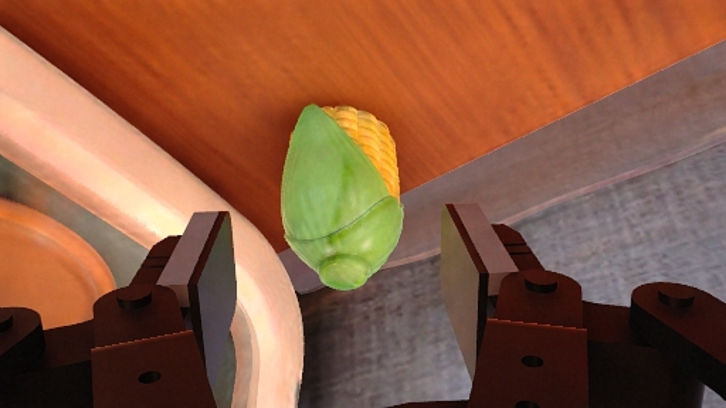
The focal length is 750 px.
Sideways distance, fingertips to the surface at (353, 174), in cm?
0.5 to the right
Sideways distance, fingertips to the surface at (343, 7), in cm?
0.3 to the right
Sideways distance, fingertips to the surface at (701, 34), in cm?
10.0 to the right
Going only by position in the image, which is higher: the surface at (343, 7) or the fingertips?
The surface at (343, 7).
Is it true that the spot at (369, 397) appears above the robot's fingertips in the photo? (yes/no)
No.
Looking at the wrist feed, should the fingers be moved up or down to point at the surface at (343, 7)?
up
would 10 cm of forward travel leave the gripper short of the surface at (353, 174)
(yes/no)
No.
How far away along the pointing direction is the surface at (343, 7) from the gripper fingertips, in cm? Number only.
6.1
